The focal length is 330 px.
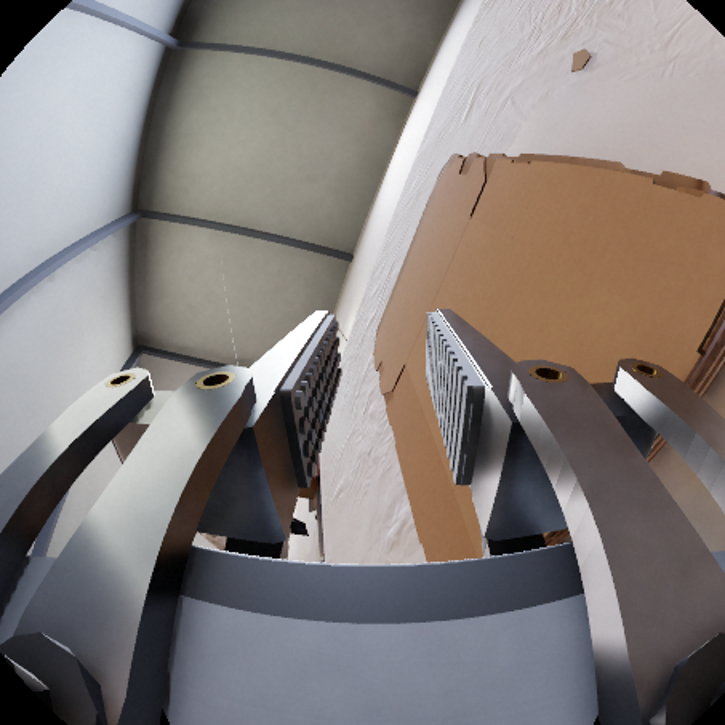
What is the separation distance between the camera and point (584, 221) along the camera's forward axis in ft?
0.366

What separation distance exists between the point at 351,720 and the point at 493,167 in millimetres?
259

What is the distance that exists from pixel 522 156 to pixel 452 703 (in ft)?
0.785

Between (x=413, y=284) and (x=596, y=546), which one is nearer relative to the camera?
(x=596, y=546)

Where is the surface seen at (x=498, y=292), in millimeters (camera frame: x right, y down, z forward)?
(76, -40, 170)

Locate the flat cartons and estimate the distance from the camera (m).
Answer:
[700, 184], 0.057 m

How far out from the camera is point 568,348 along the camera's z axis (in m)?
0.115

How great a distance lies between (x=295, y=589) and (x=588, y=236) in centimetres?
15.3

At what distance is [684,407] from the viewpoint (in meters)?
0.028

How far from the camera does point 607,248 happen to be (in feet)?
0.326

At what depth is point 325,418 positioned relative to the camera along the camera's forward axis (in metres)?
0.078

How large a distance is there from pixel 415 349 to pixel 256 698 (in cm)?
26.2

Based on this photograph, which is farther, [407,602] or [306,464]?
[306,464]

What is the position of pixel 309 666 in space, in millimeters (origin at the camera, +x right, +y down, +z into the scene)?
(-4, 18, 14)

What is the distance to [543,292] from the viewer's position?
13.5 centimetres

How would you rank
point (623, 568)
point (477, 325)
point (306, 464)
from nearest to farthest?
point (623, 568) → point (306, 464) → point (477, 325)

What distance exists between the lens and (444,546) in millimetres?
165

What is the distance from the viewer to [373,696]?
1.2cm
